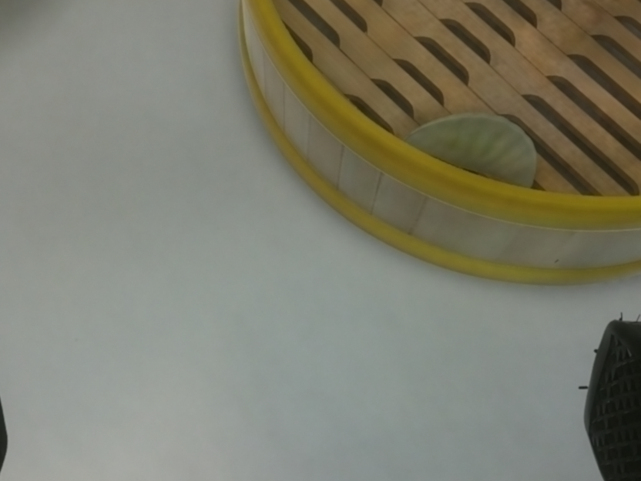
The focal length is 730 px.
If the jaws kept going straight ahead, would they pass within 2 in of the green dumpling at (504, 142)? no
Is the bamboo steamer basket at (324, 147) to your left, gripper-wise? no
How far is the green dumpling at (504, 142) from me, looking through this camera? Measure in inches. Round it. 11 in
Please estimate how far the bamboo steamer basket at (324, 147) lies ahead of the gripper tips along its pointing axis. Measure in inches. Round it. 7 in
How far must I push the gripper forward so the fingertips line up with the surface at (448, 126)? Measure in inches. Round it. 7 in
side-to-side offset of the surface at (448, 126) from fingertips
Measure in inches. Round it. right: 3 in
